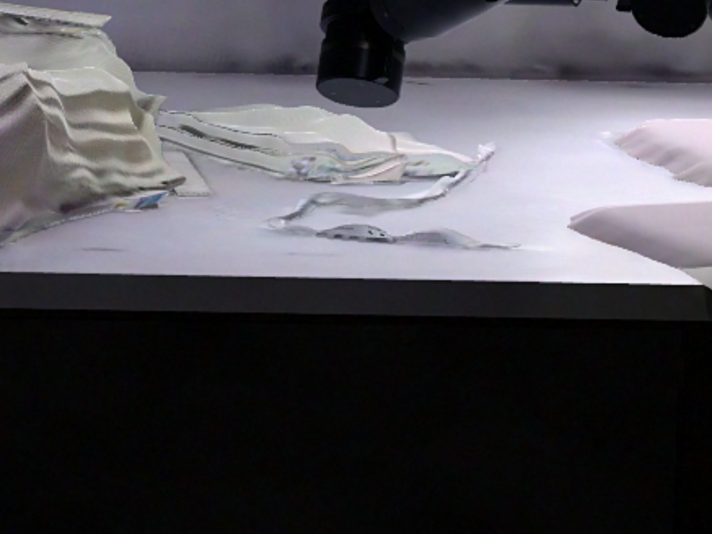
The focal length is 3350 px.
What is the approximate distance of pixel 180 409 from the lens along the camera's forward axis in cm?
422.3

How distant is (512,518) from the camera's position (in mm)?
4253

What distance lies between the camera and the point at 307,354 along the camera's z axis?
13.811 ft

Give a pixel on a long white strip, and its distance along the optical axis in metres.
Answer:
(466, 175), 3.417 metres

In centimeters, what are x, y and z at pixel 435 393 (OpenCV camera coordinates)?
(10.1, 15.9, 422.0)

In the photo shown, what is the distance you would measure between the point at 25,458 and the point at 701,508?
85.2 cm

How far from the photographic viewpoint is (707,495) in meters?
4.162

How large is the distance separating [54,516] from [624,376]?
74.3 centimetres

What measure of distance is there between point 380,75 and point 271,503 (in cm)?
146.9

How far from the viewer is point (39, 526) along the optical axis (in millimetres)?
4252

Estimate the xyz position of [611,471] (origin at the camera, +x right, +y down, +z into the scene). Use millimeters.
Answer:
(324, 259, 4241)

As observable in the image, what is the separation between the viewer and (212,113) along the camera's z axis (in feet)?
11.805

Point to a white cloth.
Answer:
(678, 236)

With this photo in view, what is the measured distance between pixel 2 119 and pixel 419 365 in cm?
128.4

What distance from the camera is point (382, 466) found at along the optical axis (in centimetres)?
423.9

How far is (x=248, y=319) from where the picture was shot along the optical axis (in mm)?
3243
